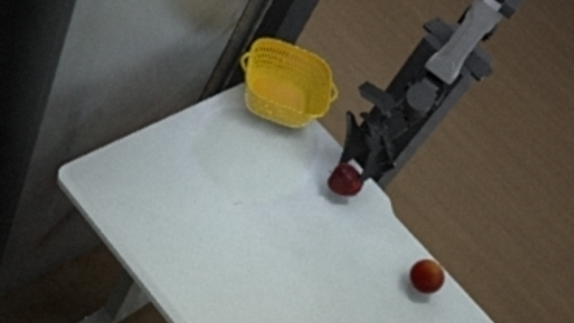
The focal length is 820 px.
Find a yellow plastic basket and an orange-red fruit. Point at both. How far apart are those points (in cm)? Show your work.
Yellow plastic basket: at (269, 84), depth: about 187.8 cm
Orange-red fruit: at (422, 270), depth: about 163.4 cm
Gap across the image: about 49.9 cm
Depth gap = 187.8 - 163.4 = 24.4 cm
Distance = sqrt(gap across the image^2 + depth gap^2) = sqrt(49.9^2 + 24.4^2) = 55.5 cm
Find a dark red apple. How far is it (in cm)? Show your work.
Location: (345, 182)
Opposite edges: (333, 170), (357, 193)
Size in the image = sqrt((357 - 333)^2 + (193 - 170)^2) = 33 px
Physical size: about 7.0 cm
Depth = focal length * physical size / size in the image = 820 * 7.0 / 33 = 173.9 cm
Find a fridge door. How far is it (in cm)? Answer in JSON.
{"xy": [242, 34], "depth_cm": 182.7}
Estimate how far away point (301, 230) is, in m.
1.665
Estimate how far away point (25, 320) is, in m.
2.171
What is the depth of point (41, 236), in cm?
199.8
